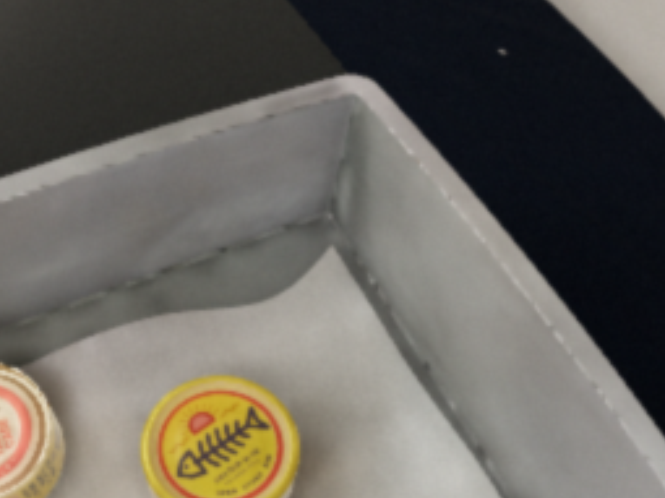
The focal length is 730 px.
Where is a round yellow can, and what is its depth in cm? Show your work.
Pixel: (225, 475)
Edges: (141, 457), (299, 457)
Size in the image = 299 − 141 = 158 px
Actual size ≈ 7.2 cm
Depth = focal length × actual size / size in the image = 730 × 7.2 / 158 = 33.3 cm
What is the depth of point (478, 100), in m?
0.527
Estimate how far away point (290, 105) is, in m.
0.360
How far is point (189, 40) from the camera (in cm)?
56.1
